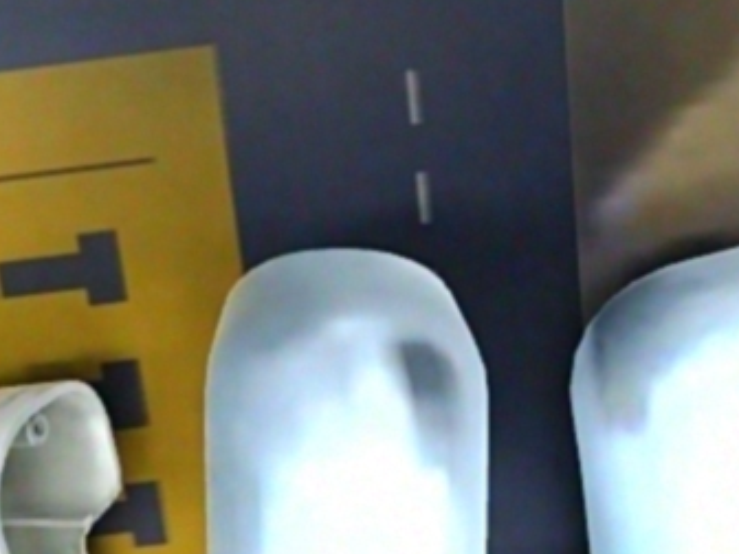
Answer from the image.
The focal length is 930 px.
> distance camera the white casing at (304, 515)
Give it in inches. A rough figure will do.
3
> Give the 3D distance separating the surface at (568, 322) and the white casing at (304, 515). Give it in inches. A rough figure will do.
3
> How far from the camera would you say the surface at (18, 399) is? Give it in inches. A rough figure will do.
5
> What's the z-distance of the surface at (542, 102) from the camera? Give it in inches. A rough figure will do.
6
